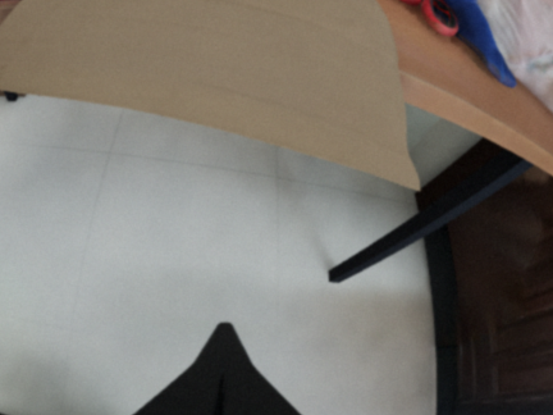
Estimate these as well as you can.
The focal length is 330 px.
Operator: What distance is there between the red handled scissors at 449,30 and the white plastic bag at 549,53 (cm)? A rough figure will do.
Robot: 16cm.
Operator: Is distance camera to the white plastic bag at 549,53 smaller than 58cm? Write 1 for yes and 0 for no.
Robot: 1
Operator: Tell me how far into the scene the red handled scissors at 449,30 sits, measured from the camera. (in cm) A rough figure will do.
Robot: 28cm.
Operator: So which is further, the point at 195,19 or the point at 517,131?
Robot: The point at 517,131.
Operator: Calculate the distance from the point at 277,97 to the point at 170,22. (in cm) A rough figure will do.
Robot: 7cm.
